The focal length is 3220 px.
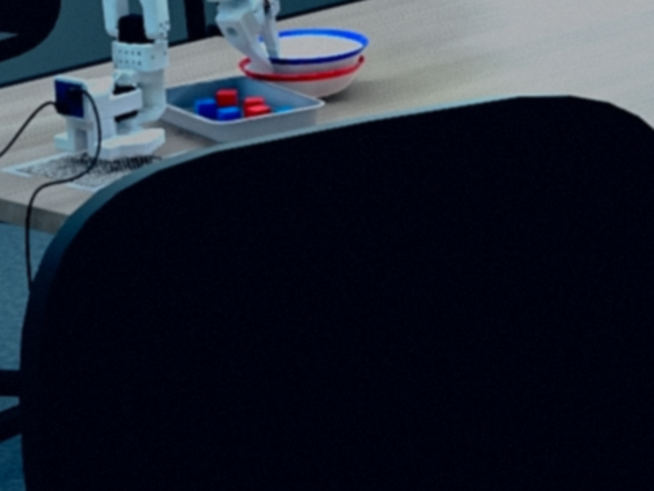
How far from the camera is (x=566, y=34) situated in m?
3.822

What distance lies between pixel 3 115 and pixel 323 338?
5.848ft

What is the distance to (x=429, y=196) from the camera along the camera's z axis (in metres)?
1.857

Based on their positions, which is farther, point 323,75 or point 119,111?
point 323,75

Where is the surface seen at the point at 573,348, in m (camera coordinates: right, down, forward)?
(0.146, 0.061, 1.909)

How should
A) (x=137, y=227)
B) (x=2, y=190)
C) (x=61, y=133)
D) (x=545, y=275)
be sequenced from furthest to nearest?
(x=61, y=133) → (x=2, y=190) → (x=545, y=275) → (x=137, y=227)

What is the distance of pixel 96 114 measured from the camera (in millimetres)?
3229

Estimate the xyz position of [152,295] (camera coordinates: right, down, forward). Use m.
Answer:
(-0.097, 0.028, 1.778)

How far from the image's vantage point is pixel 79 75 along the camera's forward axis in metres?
3.746

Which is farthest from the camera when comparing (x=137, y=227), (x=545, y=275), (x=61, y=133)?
(x=61, y=133)

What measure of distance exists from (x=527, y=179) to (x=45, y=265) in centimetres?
30.1

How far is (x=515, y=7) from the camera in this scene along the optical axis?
3.991 metres

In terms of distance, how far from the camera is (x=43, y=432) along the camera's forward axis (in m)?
1.753

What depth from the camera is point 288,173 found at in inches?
71.39

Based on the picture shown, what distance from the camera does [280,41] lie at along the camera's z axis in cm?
362.8

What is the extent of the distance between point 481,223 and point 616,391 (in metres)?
0.140

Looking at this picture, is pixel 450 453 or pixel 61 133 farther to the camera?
pixel 61 133

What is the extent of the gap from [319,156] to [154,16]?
59.08 inches

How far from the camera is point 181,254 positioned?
5.857ft

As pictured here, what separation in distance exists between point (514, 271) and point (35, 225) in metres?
1.356

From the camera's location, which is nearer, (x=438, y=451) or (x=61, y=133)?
(x=438, y=451)

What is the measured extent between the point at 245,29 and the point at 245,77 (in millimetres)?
108

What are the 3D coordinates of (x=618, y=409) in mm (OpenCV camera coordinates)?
(174, 98, 1926)
